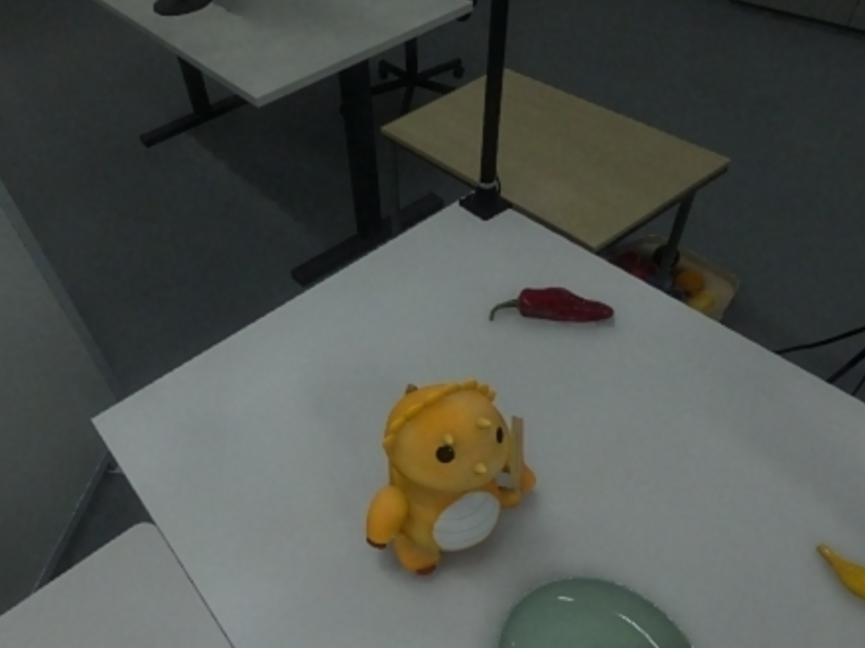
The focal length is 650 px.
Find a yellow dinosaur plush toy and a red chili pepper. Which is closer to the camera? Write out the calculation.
Yellow dinosaur plush toy: at (430, 473), depth ≈ 63.4 cm
Red chili pepper: at (556, 304), depth ≈ 97.5 cm
Depths: 63.4 < 97.5
Closer to the camera: yellow dinosaur plush toy
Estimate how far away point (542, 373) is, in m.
0.931
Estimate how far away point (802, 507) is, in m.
0.758
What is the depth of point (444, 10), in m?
1.876
